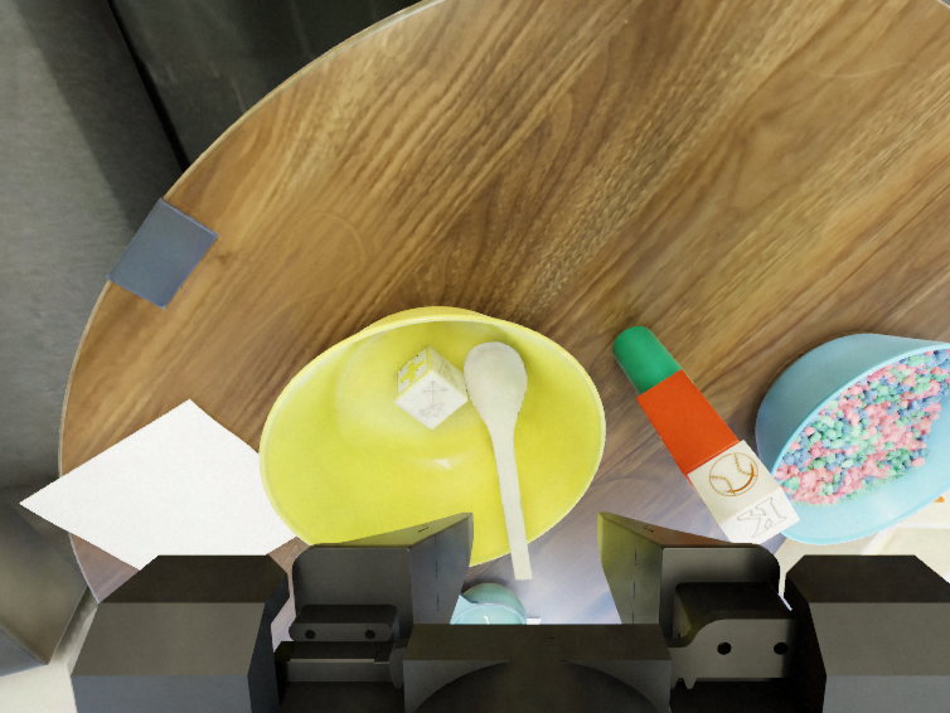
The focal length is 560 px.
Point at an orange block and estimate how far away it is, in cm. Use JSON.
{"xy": [678, 422], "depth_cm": 27.6}
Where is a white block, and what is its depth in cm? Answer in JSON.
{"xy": [421, 388], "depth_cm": 30.2}
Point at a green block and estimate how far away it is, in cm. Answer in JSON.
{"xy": [631, 354], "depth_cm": 33.3}
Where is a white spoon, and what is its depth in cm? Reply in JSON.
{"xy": [488, 369], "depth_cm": 33.6}
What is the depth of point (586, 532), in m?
0.453
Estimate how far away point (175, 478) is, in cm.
33.4
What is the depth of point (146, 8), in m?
1.012
